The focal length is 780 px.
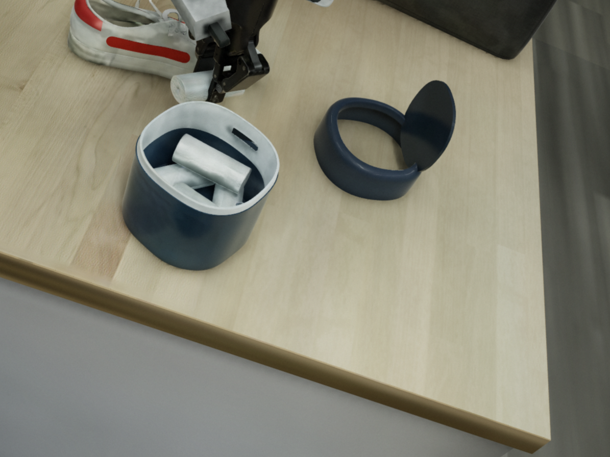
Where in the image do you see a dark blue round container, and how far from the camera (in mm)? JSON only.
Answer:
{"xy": [182, 223], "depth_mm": 741}

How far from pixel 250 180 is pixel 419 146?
9.15 inches

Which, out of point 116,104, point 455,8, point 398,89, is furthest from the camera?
point 455,8

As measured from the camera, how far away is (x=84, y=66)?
0.920 metres

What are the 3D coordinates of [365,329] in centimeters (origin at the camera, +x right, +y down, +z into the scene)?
(6.5, 10.9, 83.2)

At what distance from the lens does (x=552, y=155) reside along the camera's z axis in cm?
264.8

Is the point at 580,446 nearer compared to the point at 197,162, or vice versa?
the point at 197,162

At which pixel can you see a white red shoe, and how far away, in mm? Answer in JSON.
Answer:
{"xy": [97, 35], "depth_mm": 894}

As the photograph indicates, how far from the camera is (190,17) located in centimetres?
68.6

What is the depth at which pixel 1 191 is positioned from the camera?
77.8 cm

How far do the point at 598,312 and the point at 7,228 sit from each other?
190.6cm

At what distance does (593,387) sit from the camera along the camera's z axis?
2.077 m

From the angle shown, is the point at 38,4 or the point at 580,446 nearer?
the point at 38,4

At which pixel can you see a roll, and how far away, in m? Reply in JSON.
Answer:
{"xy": [230, 170], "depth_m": 0.814}

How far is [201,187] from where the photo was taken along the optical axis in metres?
0.851

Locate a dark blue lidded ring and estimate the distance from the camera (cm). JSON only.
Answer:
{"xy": [422, 126], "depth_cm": 95.4}

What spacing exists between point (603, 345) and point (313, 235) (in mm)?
1576

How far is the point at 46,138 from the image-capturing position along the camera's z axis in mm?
836

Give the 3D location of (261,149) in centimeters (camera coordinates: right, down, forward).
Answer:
(-4.5, -8.3, 81.1)

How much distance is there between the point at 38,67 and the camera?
89.4 centimetres

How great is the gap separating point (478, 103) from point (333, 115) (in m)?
0.309
